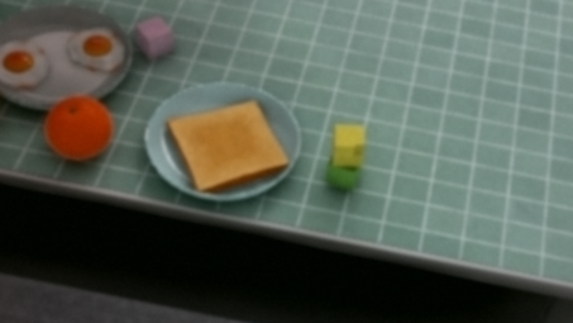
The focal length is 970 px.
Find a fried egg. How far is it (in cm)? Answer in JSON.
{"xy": [12, 65], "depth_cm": 118.7}
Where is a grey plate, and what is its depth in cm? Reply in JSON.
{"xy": [73, 79], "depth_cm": 120.7}
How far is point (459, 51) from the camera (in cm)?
133.3
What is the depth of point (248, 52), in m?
1.281
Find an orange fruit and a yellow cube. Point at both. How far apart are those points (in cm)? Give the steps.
Orange fruit: at (66, 124), depth ≈ 108.6 cm
Yellow cube: at (353, 151), depth ≈ 111.2 cm
Difference in the image plane ≈ 32.2 cm
Depth difference = 111.2 − 108.6 = 2.6 cm
Total distance = √(difference in the image plane² + depth difference²) = √(32.2² + 2.6²) = 32.3 cm
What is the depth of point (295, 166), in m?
1.168
